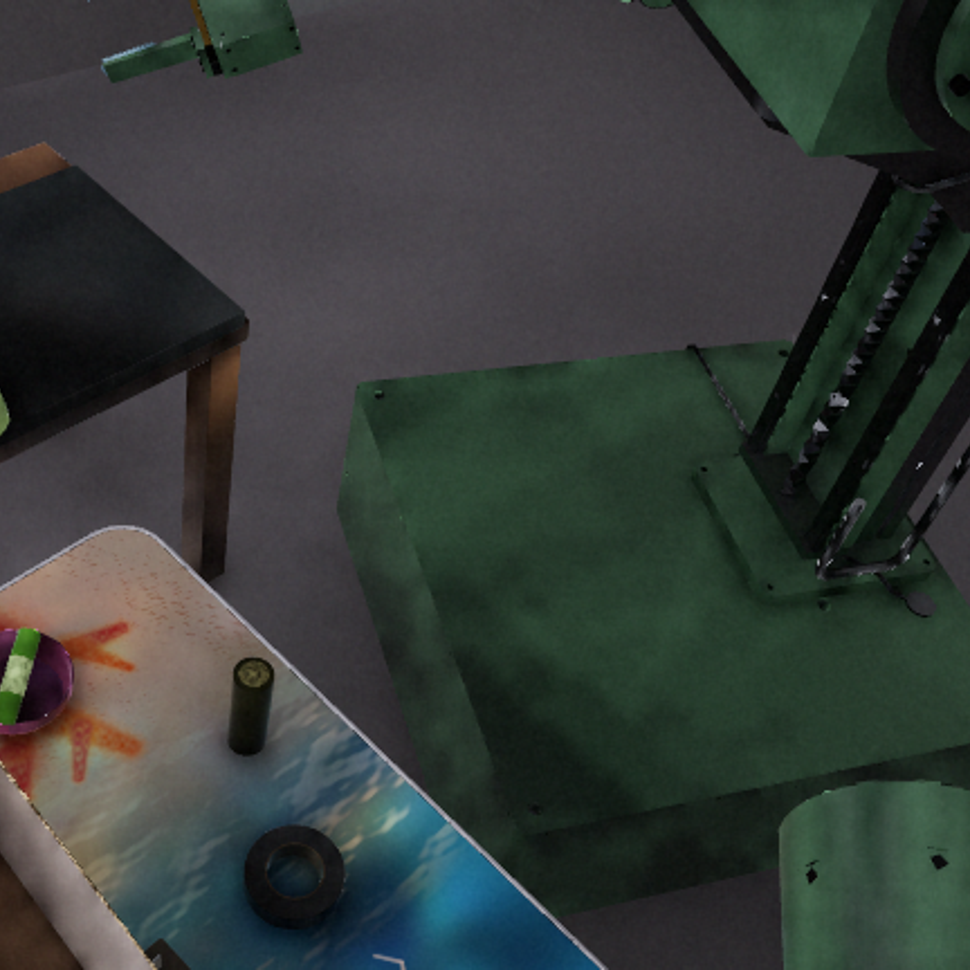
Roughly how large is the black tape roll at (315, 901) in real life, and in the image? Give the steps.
Physical size ~ 6.1 cm
Opposite edges: (294, 824), (294, 929)
Size in pixels = 929 - 824 = 105 px
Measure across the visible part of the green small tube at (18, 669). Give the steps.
Physical size ~ 6.3 cm
Opposite edges: (2, 723), (31, 628)
Size in pixels = sqrt((31 - 2)**2 + (723 - 628)**2) = 99 px
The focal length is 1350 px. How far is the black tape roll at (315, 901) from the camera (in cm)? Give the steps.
Distance = focal length * physical size / size in pixels = 1350 * 6.1 / 105 = 78.4 cm
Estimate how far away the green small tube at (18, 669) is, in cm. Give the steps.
Distance = focal length * physical size / size in pixels = 1350 * 6.3 / 99 = 85.9 cm
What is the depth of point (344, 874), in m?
0.788
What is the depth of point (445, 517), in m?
1.267
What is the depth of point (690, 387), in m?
1.438
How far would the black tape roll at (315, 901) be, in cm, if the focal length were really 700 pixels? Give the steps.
Distance = focal length * physical size / size in pixels = 700 * 6.1 / 105 = 40.7 cm
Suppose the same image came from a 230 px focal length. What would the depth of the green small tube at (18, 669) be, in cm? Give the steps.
Distance = focal length * physical size / size in pixels = 230 * 6.3 / 99 = 14.6 cm
